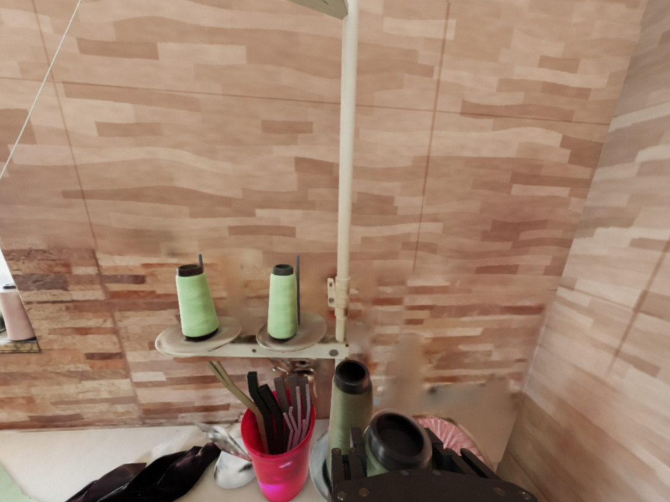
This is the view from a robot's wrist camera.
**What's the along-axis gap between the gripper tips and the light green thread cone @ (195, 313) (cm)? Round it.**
17 cm along the approach axis.

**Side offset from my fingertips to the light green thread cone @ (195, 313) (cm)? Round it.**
Something like 24 cm to the left.

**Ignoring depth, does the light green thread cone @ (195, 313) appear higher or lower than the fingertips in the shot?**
In the shot, the light green thread cone @ (195, 313) appears higher than the fingertips.

